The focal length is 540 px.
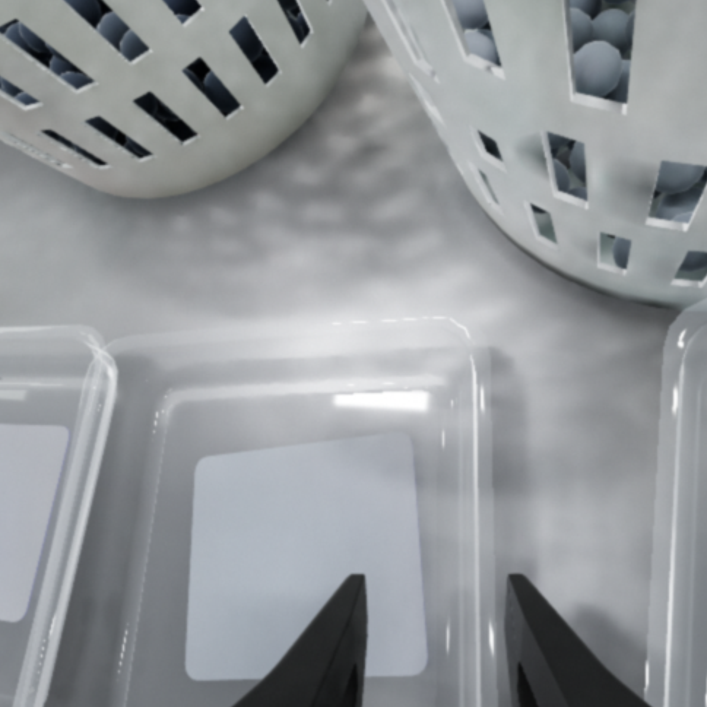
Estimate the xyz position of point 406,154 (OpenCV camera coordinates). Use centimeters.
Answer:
(2.0, -6.2, 16.8)

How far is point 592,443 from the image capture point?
12.4cm

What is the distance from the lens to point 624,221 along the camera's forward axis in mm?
86

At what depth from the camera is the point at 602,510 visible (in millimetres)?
119

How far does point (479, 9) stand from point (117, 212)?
0.460 feet

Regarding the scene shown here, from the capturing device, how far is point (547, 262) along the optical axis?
133 mm

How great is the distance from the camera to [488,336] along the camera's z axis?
142 millimetres

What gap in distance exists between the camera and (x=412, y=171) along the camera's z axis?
165mm

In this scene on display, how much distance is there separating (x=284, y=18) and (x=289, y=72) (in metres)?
0.02

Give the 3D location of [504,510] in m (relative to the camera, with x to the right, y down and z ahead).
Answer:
(0.040, 0.039, 0.128)

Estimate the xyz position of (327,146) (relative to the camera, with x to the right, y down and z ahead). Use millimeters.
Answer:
(-5, -67, 180)

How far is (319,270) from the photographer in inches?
6.64

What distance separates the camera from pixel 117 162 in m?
0.18

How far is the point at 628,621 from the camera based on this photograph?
0.11m

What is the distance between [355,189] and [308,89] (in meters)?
0.04

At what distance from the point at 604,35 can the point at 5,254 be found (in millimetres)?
218

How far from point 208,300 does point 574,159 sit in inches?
4.64
